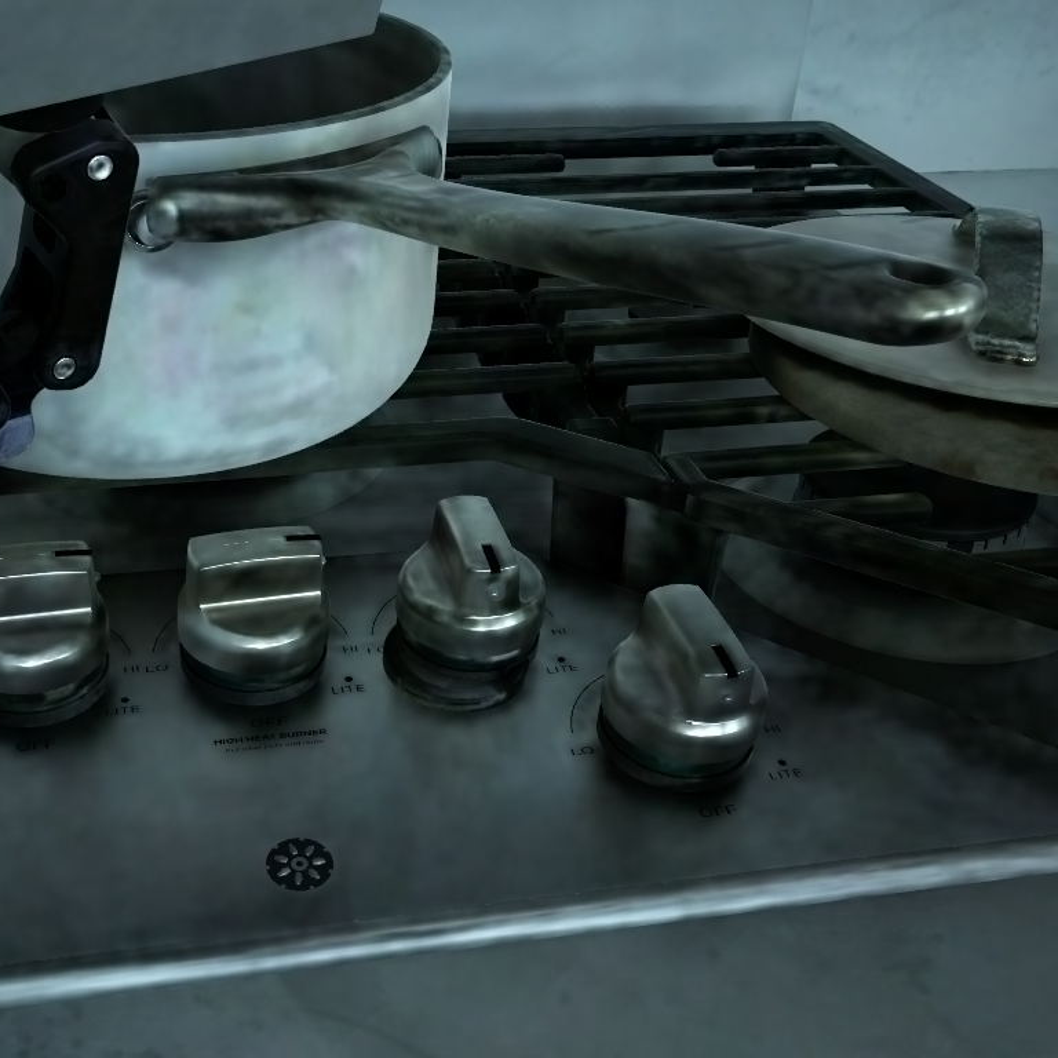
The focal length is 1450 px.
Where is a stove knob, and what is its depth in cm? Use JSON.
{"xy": [19, 627], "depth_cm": 38.4}
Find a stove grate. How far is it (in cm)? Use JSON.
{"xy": [992, 577], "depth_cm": 40.1}
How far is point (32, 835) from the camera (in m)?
0.359
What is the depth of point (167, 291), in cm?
38.1
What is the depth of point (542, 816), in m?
0.372
